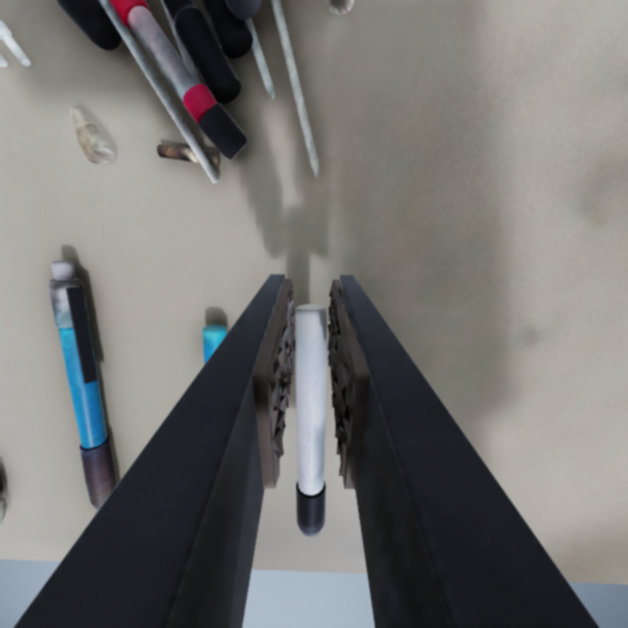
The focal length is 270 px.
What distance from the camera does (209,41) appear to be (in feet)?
0.282

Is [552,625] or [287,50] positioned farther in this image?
[287,50]

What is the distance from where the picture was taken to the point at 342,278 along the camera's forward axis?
74 mm

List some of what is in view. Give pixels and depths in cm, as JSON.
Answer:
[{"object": "thin grey rod", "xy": [147, 73], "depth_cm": 8.7}, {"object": "black cylinder", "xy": [195, 23], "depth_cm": 8.4}, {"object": "blue pen", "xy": [83, 404], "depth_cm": 12.0}, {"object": "red pen barrel", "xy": [164, 55], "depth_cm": 8.3}, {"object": "white pen barrel", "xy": [315, 377], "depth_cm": 8.2}]

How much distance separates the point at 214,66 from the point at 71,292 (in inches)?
3.90

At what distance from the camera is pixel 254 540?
39mm

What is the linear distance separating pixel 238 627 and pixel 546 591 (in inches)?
1.29

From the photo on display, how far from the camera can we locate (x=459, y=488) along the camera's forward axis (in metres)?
0.022

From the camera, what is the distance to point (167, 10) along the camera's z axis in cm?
9.0

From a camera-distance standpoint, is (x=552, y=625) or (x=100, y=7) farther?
(x=100, y=7)

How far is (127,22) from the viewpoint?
83 mm

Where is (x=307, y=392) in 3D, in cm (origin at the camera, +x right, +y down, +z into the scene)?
(-0.2, 2.4, 8.4)

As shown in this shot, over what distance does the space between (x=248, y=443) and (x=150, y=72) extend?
0.119 metres

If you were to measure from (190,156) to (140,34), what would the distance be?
0.033 m

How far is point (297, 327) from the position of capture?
8.0cm

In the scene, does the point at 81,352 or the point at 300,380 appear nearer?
the point at 300,380

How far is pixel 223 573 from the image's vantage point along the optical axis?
0.025 metres

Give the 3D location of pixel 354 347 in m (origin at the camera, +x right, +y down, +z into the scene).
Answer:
(0.006, 0.005, 0.042)
